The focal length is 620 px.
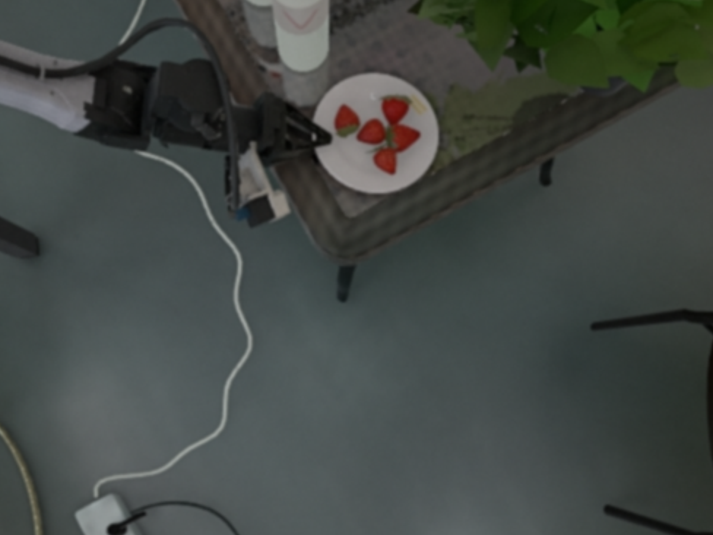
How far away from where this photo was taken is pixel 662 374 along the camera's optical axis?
4.734ft

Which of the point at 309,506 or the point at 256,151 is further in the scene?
the point at 309,506

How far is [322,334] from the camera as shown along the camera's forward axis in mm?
1415

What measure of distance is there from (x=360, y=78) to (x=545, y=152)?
249mm

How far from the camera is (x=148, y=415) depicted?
1.359m

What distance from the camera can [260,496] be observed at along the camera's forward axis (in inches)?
52.90

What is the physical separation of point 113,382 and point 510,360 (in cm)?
89.7

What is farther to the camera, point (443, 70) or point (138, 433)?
point (138, 433)

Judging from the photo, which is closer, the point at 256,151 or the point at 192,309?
the point at 256,151

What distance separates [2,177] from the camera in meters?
1.438

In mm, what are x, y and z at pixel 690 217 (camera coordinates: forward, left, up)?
(1512, -741, 113)

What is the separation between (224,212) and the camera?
145.4cm

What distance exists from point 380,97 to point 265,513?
953mm

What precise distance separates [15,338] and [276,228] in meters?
0.668

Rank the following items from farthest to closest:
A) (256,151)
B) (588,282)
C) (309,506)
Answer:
(588,282)
(309,506)
(256,151)

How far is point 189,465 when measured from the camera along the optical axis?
4.414ft

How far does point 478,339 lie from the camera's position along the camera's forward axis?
4.704 feet

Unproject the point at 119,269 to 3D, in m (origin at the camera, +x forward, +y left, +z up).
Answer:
(1.415, 0.564, -0.005)

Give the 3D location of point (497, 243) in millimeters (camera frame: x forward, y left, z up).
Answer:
(1476, -315, 55)

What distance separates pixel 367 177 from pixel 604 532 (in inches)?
40.36

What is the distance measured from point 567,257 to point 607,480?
1.581 ft

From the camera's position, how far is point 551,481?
4.553ft

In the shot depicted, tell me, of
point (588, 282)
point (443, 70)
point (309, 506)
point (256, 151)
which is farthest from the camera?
point (588, 282)
